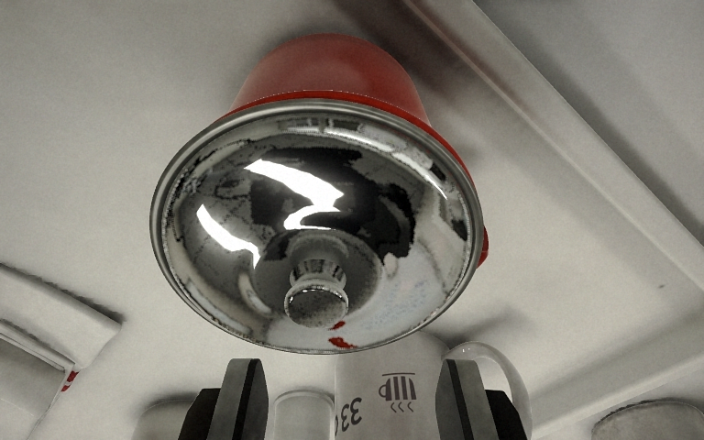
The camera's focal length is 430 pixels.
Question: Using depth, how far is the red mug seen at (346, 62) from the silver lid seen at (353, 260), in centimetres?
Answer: That's roughly 6.3 cm.

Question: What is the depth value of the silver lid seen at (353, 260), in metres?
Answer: 0.115 m, roughly.

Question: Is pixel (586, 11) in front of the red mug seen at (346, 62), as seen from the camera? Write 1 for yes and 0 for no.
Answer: 0

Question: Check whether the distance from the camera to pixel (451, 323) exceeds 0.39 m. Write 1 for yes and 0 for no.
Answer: 0

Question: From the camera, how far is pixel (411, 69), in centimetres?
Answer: Maybe 17.5 cm.

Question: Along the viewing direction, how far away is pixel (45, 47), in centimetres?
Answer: Roughly 16.9 cm from the viewpoint.

